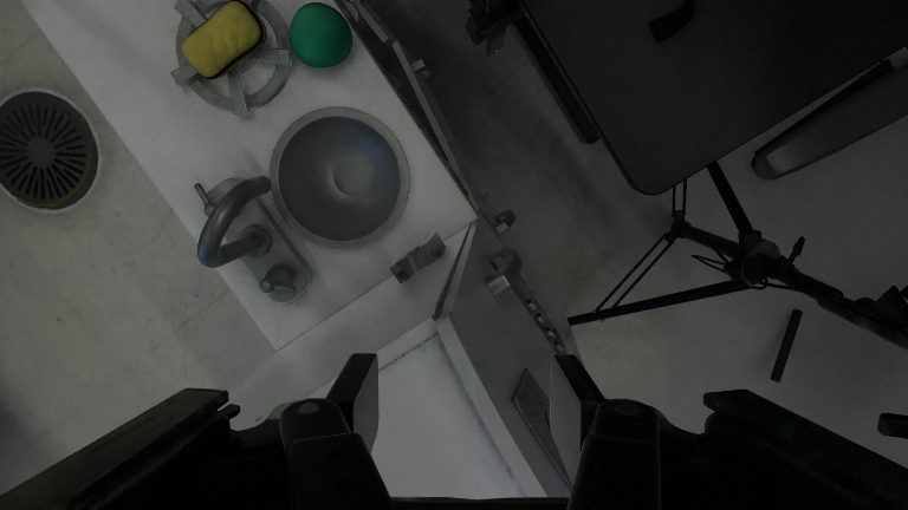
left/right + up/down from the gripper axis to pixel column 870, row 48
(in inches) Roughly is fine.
Right by 11 inches and up by 5 inches.
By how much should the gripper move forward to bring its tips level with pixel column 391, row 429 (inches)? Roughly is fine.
6 inches.
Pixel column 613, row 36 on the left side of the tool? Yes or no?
No.
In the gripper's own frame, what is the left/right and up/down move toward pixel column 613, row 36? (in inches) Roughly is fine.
Right by 4 inches and up by 6 inches.
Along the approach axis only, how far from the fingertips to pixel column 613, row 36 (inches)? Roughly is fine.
11 inches.
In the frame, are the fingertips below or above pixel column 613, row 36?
Below.
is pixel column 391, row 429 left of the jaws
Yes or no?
Yes.
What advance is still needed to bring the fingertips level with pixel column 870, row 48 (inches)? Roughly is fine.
10 inches.
